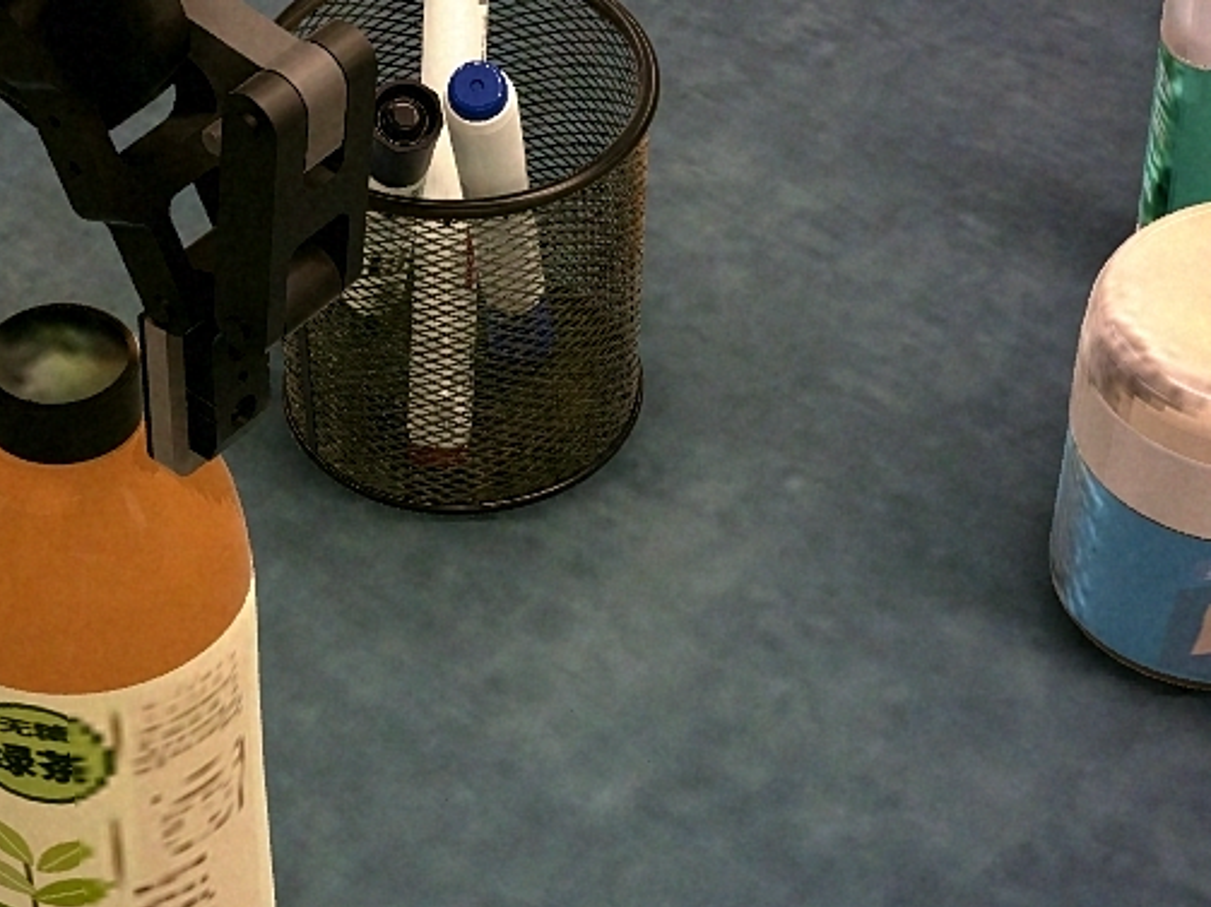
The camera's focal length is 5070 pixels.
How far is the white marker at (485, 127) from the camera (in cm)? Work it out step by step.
Actual span ≈ 1.5 cm
Edge pixels: (447, 133), (520, 123)
Apparent span = √((520 − 447)² + (133 − 123)²) = 74 px
Depth = focal length × actual span / apparent span = 5070 × 1.5 / 74 = 102.8 cm
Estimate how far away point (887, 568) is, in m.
1.132
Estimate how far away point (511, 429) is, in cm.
113.0
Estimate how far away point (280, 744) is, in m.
1.101
